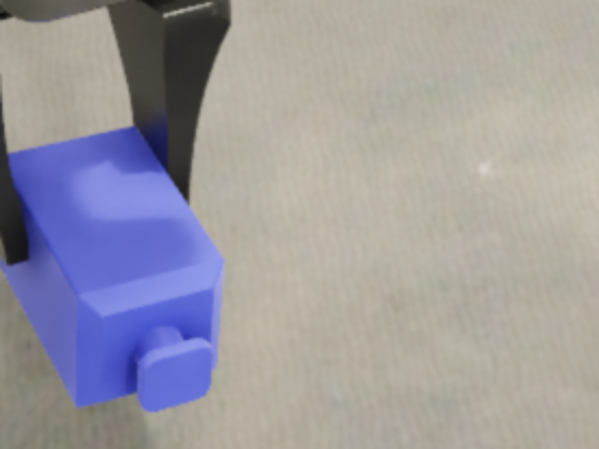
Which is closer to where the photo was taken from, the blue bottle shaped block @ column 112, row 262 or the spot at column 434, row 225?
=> The blue bottle shaped block @ column 112, row 262.
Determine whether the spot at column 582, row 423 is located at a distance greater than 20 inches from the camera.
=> Yes.
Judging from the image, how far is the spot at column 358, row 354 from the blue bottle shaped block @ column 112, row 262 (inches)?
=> Roughly 5.4 inches.
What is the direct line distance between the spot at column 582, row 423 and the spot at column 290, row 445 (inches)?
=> Roughly 4.0 inches.
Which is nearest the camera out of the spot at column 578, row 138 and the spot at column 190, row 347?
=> The spot at column 190, row 347.
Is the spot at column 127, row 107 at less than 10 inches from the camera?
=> No.
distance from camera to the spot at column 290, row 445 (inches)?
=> Roughly 25.3 inches.
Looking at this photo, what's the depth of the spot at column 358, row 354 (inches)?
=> Roughly 26.4 inches.
